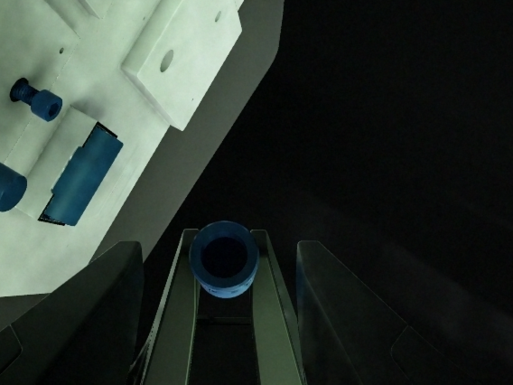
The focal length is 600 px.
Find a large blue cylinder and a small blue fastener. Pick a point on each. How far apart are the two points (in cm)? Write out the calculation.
Large blue cylinder: at (71, 201), depth ≈ 34.3 cm
Small blue fastener: at (38, 99), depth ≈ 26.8 cm
Difference in the image plane ≈ 5.1 cm
Depth difference = 34.3 - 26.8 = 7.5 cm
Straight-line distance = sqrt(difference in the image plane^2 + depth difference^2) = sqrt(5.1^2 + 7.5^2) = 9.1 cm
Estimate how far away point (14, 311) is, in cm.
43.8
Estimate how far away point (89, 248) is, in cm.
49.8
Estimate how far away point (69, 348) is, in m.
0.080
